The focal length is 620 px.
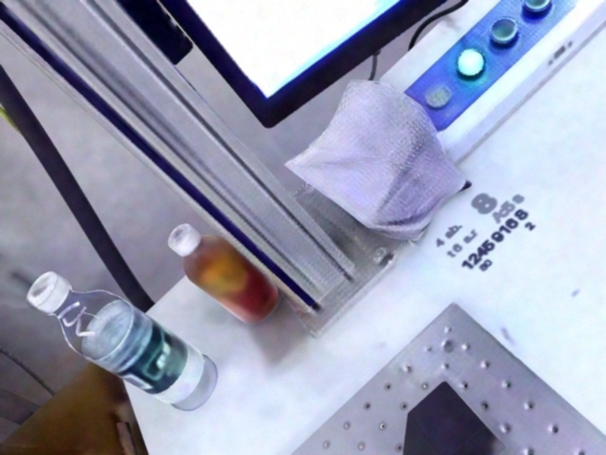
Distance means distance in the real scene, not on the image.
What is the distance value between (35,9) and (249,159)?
19.7cm

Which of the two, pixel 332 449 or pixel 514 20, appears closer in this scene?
pixel 332 449

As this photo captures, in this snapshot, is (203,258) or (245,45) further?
(203,258)

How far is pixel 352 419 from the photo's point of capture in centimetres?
55.1

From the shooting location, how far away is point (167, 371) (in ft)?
2.02

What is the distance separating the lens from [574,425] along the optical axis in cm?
45.1

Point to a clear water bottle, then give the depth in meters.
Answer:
(99, 311), 0.563 meters

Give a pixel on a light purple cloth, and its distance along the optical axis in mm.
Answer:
(367,155), 640 mm

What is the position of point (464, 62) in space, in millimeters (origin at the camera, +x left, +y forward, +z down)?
(-172, 667, -177)

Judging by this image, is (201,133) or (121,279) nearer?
(201,133)

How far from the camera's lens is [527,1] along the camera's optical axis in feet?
2.19

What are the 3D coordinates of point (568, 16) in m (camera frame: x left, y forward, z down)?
(-0.283, 0.665, -0.224)

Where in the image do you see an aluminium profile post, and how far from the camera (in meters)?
(226,178), 0.528 meters

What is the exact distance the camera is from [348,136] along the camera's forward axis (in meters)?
0.67

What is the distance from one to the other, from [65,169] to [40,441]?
0.51 metres

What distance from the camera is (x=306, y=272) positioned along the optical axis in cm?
61.8

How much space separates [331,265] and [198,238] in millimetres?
137

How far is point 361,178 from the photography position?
634mm

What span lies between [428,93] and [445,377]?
1.031 ft

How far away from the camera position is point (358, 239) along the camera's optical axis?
662mm
